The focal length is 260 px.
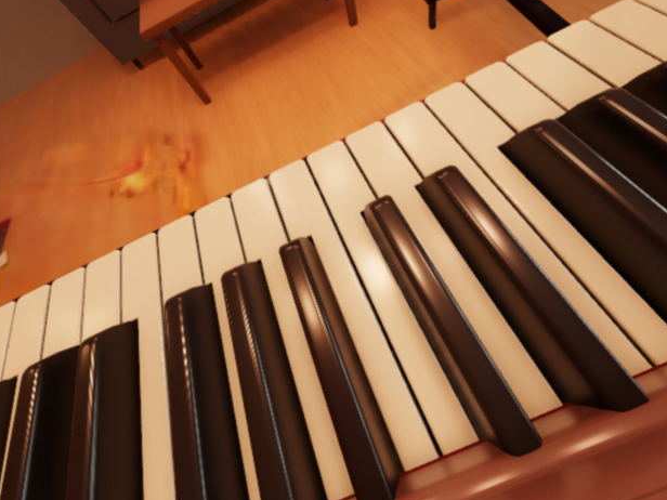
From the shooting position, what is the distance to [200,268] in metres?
0.134

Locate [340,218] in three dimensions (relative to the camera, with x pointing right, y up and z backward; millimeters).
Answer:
(4, 15, -123)

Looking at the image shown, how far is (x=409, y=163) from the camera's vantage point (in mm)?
125

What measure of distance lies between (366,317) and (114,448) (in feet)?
0.350

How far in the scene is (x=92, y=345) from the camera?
111mm

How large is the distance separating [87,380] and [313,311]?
95mm

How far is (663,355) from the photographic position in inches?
3.05

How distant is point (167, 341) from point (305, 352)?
0.054 m

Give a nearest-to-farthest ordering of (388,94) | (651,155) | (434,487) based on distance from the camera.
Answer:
(434,487)
(651,155)
(388,94)

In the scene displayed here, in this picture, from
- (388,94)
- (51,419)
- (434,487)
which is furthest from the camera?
(388,94)

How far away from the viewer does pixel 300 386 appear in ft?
0.328

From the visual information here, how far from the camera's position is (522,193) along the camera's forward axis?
106mm

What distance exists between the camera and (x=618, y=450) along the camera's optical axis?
57mm

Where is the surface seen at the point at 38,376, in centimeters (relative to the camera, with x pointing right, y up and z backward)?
(-12.4, -5.3, -11.3)

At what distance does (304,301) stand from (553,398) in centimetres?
8.5

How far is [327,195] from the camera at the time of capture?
0.130 meters

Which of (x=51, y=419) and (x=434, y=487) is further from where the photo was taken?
(x=51, y=419)

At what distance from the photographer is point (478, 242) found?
0.298 feet

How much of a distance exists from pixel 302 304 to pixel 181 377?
0.051 meters

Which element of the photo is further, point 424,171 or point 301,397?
point 424,171

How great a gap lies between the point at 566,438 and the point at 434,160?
10.7 centimetres

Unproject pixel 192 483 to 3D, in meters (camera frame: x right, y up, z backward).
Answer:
(-0.043, -0.071, -0.081)

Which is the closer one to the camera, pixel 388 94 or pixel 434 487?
pixel 434 487
